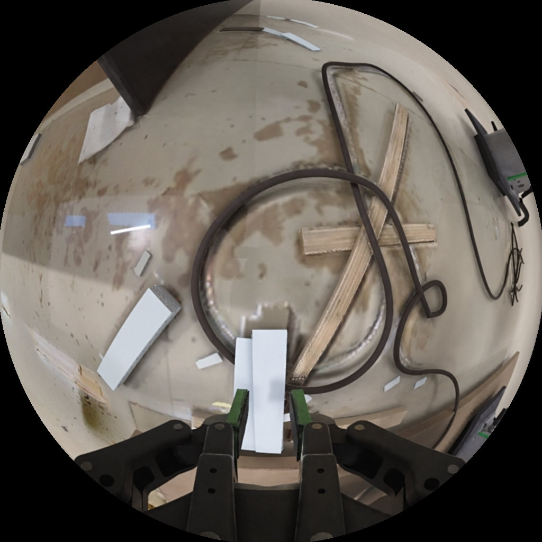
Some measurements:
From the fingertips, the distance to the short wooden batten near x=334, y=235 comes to 138 mm.
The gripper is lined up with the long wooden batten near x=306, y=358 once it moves 31 mm to the right and 19 mm up.
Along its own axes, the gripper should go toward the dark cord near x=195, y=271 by 58 mm to the left and 91 mm up.
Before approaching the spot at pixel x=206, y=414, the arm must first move 63 mm to the left and 51 mm down.
